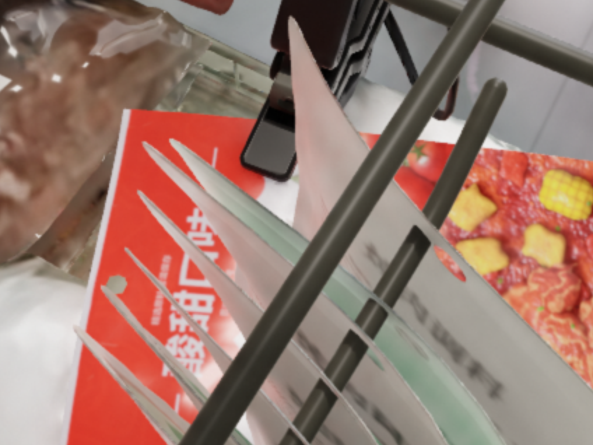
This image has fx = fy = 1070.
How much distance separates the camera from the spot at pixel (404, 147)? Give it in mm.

approx. 127 millimeters

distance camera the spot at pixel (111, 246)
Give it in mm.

approx. 421 millimeters

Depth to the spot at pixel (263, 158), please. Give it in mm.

approx. 430 millimeters

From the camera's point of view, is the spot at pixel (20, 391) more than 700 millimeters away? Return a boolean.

false

